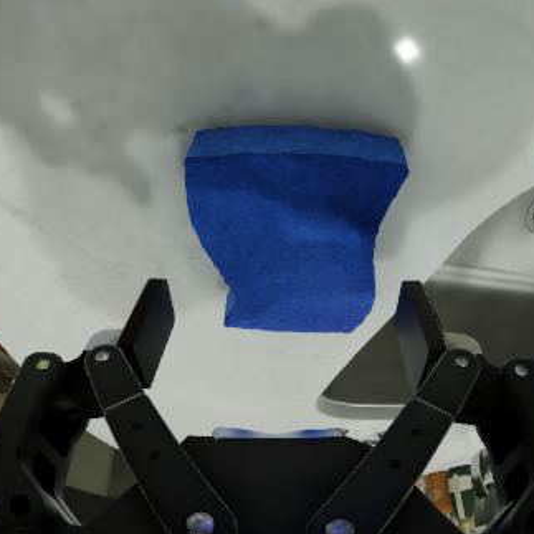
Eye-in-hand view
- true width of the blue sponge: 6.9 cm.
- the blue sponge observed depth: 13.9 cm.
